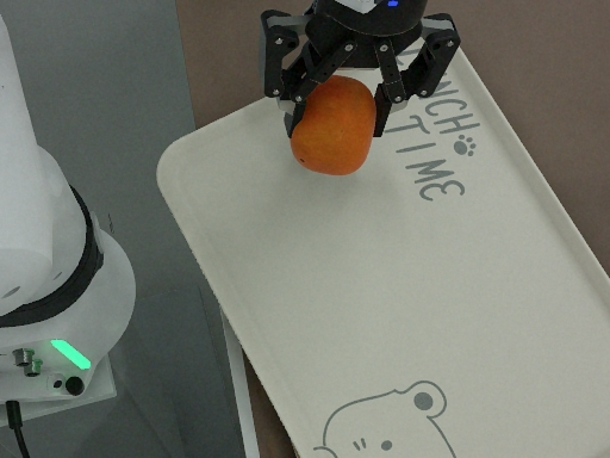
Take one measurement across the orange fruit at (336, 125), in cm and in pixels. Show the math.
True size ≈ 7.4 cm
Opposite edges: (318, 172), (355, 78)
Size in the image = √((355 − 318)² + (172 − 78)²) = 101 px
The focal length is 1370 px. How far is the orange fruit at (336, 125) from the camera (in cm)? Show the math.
Depth = focal length × true size ÷ size in the image = 1370 × 7.4 ÷ 101 = 100.4 cm
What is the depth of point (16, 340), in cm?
108.8
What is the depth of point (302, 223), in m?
1.06
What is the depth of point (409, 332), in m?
1.02
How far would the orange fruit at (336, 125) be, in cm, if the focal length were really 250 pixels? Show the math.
Depth = focal length × true size ÷ size in the image = 250 × 7.4 ÷ 101 = 18.3 cm
